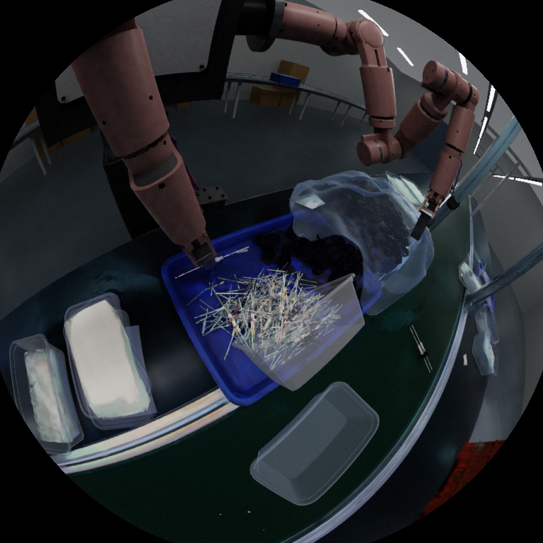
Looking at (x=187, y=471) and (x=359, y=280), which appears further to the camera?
(x=359, y=280)

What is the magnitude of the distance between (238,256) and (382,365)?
369 millimetres

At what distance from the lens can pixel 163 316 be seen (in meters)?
0.283

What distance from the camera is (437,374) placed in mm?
351

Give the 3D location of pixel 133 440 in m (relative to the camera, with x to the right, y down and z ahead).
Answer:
(-0.204, 0.250, 0.167)

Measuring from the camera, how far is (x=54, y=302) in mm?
218

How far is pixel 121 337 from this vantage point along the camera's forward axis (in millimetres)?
225

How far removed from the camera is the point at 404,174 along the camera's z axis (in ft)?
3.211

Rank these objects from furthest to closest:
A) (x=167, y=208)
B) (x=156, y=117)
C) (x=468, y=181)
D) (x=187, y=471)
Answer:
1. (x=468, y=181)
2. (x=187, y=471)
3. (x=167, y=208)
4. (x=156, y=117)

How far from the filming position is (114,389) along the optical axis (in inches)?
7.29

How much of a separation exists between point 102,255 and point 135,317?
16.1 centimetres

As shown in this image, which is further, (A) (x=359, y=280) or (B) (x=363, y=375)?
(A) (x=359, y=280)

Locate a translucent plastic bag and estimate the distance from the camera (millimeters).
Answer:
(326, 203), 422 millimeters

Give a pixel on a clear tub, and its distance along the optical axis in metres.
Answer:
(332, 422), 0.261 metres

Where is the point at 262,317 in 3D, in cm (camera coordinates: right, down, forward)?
(-1.3, 6.6, 28.4)

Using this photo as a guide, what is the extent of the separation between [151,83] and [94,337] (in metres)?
0.328

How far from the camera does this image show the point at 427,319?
43.1cm

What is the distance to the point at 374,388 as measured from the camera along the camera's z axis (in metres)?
0.308

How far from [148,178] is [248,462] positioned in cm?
37.2
